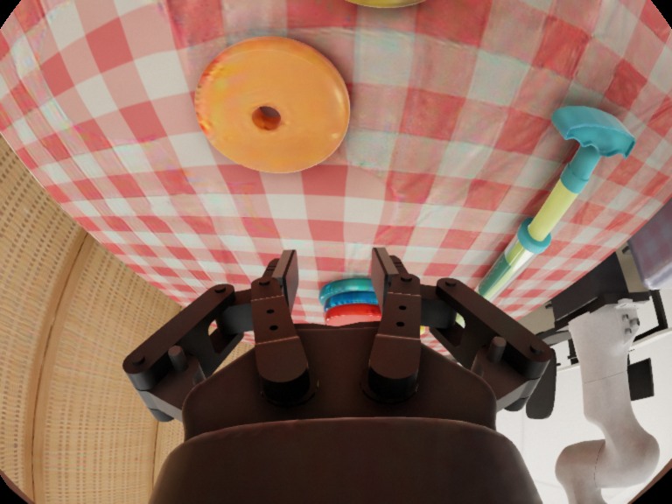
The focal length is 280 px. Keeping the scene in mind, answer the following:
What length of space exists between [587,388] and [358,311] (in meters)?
0.520

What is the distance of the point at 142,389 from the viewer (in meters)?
0.063

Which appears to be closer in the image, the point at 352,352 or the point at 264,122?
the point at 352,352

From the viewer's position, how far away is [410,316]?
81 mm

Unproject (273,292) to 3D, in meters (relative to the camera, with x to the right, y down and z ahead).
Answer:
(-0.025, 0.016, 0.107)

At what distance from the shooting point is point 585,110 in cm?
9.7

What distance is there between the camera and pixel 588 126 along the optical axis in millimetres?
95

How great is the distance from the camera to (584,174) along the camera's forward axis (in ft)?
0.402

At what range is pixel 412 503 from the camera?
1.8 cm

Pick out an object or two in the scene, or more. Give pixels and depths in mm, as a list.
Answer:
- orange ring disc [267, 75]: 110 mm
- toy pump [534, 241]: 189 mm
- blue ring disc [372, 297]: 313 mm

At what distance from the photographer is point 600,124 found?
90 millimetres

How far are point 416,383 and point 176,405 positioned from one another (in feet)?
0.216

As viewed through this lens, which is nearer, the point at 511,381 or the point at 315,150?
the point at 511,381

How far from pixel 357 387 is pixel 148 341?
69 millimetres

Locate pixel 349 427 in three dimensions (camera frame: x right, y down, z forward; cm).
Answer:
(0.2, 2.0, 2.8)

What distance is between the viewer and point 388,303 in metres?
0.089

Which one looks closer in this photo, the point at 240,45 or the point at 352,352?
the point at 352,352

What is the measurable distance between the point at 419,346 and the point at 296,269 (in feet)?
0.326
